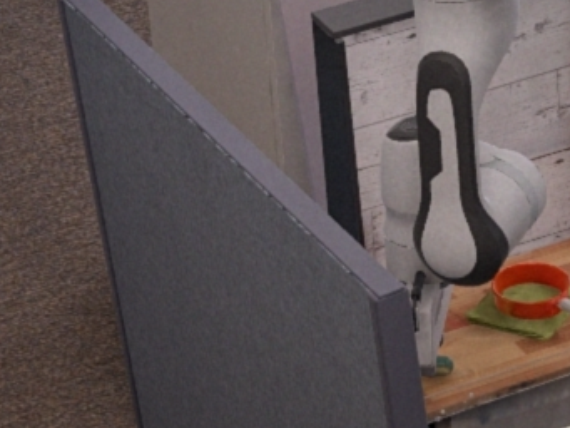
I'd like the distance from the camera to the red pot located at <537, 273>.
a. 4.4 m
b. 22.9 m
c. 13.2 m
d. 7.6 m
a. 4.4 m
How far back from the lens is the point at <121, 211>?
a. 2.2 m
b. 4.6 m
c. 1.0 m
b. 4.6 m
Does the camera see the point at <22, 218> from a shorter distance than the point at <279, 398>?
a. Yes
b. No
b. No
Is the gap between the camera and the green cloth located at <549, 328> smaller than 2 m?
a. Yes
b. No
b. No
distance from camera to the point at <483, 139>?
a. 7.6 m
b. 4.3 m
b. 4.3 m
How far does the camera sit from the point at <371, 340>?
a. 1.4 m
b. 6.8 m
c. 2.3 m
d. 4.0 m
d. 4.0 m
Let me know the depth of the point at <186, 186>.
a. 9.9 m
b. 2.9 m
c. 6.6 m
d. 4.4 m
d. 4.4 m
